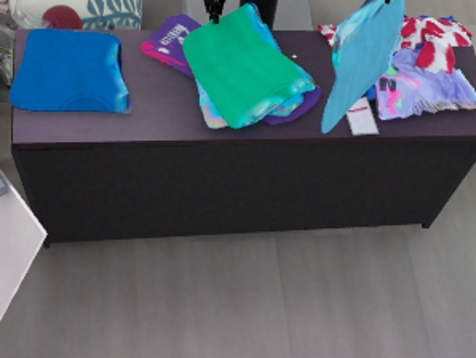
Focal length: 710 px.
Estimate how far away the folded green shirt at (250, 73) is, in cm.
210.9
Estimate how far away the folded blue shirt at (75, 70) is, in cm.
196.3
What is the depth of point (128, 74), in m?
2.041
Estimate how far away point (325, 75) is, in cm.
212.9
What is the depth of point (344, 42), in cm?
165.0
